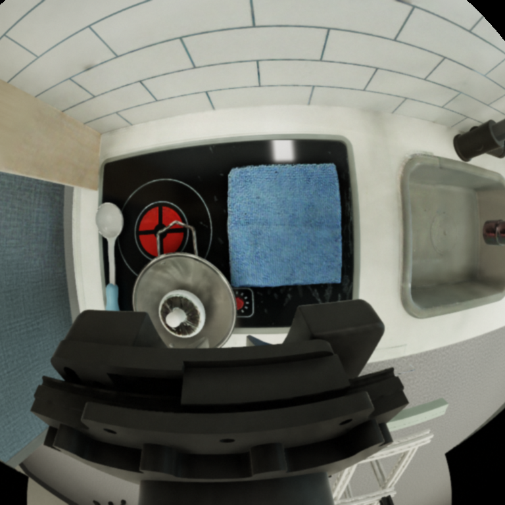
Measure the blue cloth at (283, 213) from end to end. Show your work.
Actual size ≈ 10.9 cm
Edges: (282, 164), (286, 285)
Apparent size = √((286 − 282)² + (285 − 164)²) = 121 px
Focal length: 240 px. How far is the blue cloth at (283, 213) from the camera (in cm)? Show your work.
Depth = focal length × actual size ÷ apparent size = 240 × 10.9 ÷ 121 = 21.6 cm
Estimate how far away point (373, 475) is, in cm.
85.3
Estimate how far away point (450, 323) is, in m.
0.196
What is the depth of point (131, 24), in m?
0.086
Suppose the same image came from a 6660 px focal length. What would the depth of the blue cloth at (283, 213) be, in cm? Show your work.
Depth = focal length × actual size ÷ apparent size = 6660 × 10.9 ÷ 121 = 600.0 cm
